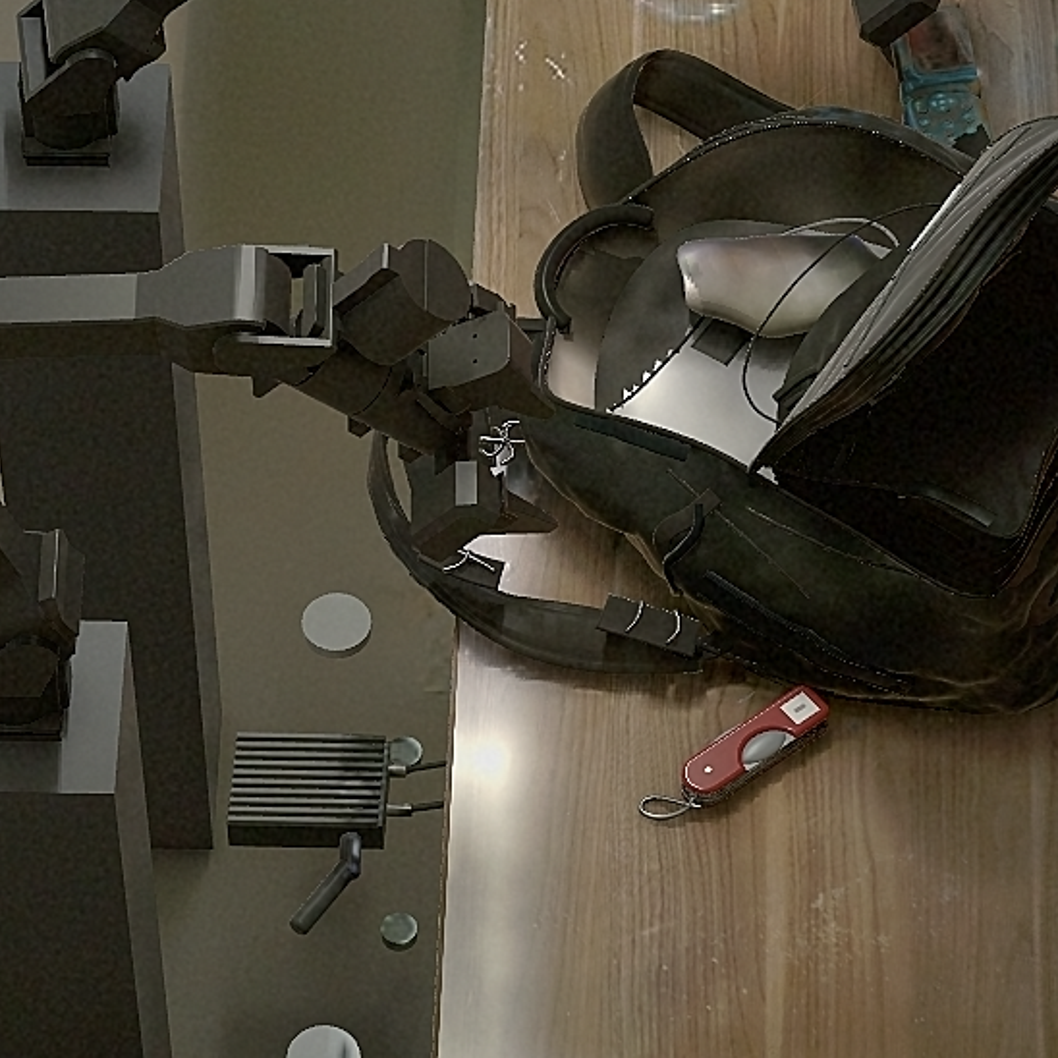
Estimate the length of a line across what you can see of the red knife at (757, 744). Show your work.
True size ≈ 14.3 cm
Edge pixels: (647, 818), (822, 701)
Apparent size = √((822 − 647)² + (818 − 701)²) = 211 px
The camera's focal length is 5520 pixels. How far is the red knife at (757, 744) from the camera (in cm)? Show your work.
Depth = focal length × true size / apparent size = 5520 × 14.3 / 211 = 374.1 cm
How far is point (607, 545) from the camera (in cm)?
380.4
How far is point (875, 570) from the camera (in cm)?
364.1
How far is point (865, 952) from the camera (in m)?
3.61
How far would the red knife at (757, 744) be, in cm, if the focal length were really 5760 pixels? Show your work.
Depth = focal length × true size / apparent size = 5760 × 14.3 / 211 = 390.4 cm
